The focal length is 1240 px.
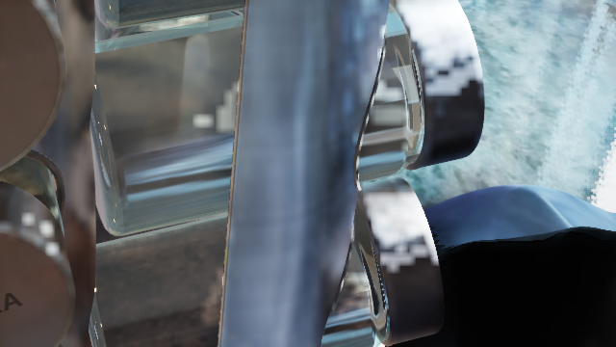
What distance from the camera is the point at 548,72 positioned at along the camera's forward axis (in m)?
0.533

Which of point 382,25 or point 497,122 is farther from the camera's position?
point 497,122

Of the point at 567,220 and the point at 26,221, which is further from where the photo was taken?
the point at 567,220

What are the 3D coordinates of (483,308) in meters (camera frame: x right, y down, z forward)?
(0.051, 0.039, 0.358)

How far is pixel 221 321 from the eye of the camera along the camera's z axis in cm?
29.4

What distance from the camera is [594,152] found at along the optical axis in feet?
1.627

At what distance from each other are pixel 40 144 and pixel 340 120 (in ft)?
0.211

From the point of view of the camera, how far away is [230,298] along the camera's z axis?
290 mm

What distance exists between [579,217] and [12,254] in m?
0.254

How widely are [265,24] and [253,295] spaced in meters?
0.075

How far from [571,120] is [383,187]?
0.649 ft

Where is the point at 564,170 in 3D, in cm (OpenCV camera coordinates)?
(10.1, -0.1, 48.6)

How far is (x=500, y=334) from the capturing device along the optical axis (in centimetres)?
34.7

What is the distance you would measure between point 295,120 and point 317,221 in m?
0.034

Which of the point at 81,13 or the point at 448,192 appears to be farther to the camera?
the point at 448,192

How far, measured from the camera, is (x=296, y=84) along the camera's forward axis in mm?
255

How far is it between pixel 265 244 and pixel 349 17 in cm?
5.9

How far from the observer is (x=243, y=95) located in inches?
9.98

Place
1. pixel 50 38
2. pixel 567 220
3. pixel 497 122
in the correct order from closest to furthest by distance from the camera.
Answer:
pixel 50 38 → pixel 567 220 → pixel 497 122

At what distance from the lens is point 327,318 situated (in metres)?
0.319

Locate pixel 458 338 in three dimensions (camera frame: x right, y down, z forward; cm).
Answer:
(4.5, 4.9, 36.8)

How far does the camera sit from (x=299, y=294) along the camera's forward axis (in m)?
0.298

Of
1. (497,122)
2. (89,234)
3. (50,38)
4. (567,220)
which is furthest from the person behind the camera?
(497,122)
